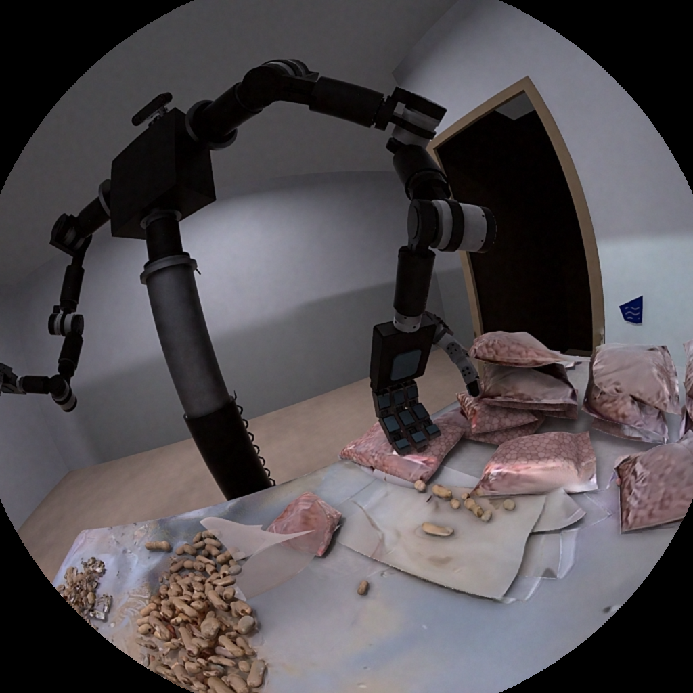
Query: What's the camera depth reading for the point at [365, 93]? (in inches) Answer in a sentence.
Result: The camera is separated from the point at [365, 93] by 12.1 in.
Query: what depth is the point at [508, 401] at
(in inches) Answer in a sentence.
Result: Measured from the camera, the point at [508, 401] is 16.7 in away.
Query: How far away does the point at [199, 184] sit from the point where this was shot? (in inches) Answer in a sentence.
Result: Judging by eye, the point at [199, 184] is 20.1 in from the camera.
Query: Give me the depth of the point at [403, 364]. (in inches) Answer in a sentence.
Result: The distance from the camera to the point at [403, 364] is 17.0 in.
Query: Pick the farther one: the point at [414, 139] or the point at [69, 345]. Answer in a sentence.
Result: Between the point at [414, 139] and the point at [69, 345], the more distant from the lens is the point at [69, 345].
Query: Now find how far the point at [414, 139] is from the point at [508, 401]. (in inches) Answer in a sentence.
Result: The distance from the point at [508, 401] to the point at [414, 139] is 20.6 in.
Query: What's the depth of the point at [114, 181] in this frame? (in inches) Answer in a sentence.
Result: Judging by eye, the point at [114, 181] is 17.1 in from the camera.
Query: What is the distance between the point at [69, 345] and the point at [365, 93], measured point to point? (in inches) Answer in a sentence.
Result: A straight line from the point at [69, 345] to the point at [365, 93] would be 39.2 in long.
